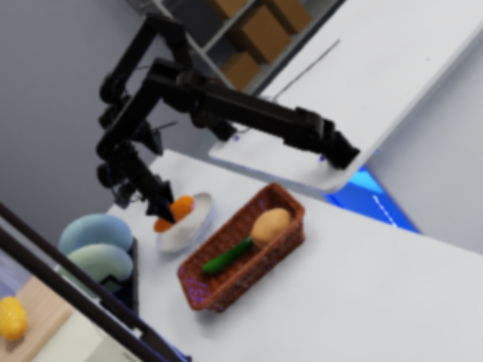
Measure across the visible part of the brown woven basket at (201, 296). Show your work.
True span ≈ 29.1 cm
Edges: (187, 301), (298, 201)
Apparent span = √((298 − 187)² + (301 − 201)²) = 149 px
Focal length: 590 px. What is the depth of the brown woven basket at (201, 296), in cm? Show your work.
Distance = focal length × true span ÷ apparent span = 590 × 29.1 ÷ 149 = 115.2 cm
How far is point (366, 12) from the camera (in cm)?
171.7
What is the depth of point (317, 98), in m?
1.550
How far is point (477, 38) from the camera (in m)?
1.311
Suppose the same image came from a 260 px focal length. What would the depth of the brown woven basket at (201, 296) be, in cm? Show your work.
Distance = focal length × true span ÷ apparent span = 260 × 29.1 ÷ 149 = 50.8 cm
